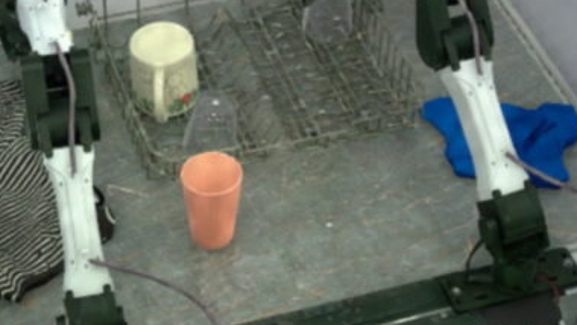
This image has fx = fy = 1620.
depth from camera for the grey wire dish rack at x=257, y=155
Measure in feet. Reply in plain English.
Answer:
Seen from the camera, the grey wire dish rack at x=257, y=155 lies at a depth of 8.1 feet.
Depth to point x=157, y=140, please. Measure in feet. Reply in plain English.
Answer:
The image puts point x=157, y=140 at a depth of 8.3 feet.
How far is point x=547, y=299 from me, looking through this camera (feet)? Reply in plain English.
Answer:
From where the picture was taken, point x=547, y=299 is about 7.7 feet away.
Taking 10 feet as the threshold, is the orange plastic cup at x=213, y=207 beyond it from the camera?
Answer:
no
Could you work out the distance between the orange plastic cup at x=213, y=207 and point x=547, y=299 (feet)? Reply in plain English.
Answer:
As the crow flies, the orange plastic cup at x=213, y=207 to point x=547, y=299 is 1.6 feet.
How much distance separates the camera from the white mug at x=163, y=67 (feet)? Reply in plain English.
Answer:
From where the picture was taken, the white mug at x=163, y=67 is about 8.2 feet away.
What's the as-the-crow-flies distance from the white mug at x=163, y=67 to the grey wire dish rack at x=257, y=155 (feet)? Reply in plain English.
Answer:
A string stretched from the white mug at x=163, y=67 to the grey wire dish rack at x=257, y=155 would measure 0.7 feet.
